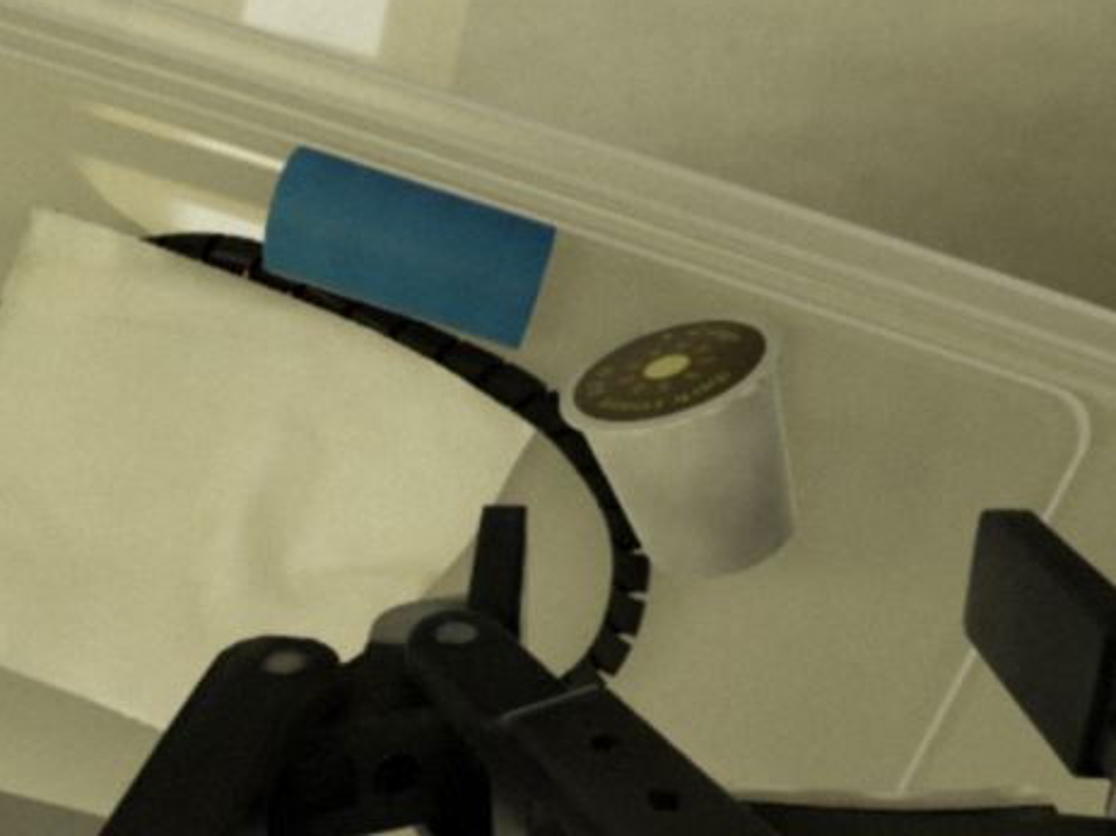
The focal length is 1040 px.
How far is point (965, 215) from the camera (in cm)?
23.8
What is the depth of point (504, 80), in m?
0.23
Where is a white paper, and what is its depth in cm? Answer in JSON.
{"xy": [153, 480], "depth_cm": 26.0}
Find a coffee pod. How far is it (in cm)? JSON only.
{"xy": [690, 398], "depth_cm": 21.0}
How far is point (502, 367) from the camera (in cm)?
24.7
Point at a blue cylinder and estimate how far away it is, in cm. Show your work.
Location: (485, 256)
Endpoints: (270, 203), (539, 290)
Apparent size = √((539 - 270)² + (290 - 203)²) = 283 px
Actual size ≈ 5.9 cm
Distance = focal length · actual size / apparent size = 1040 · 5.9 / 283 = 21.7 cm
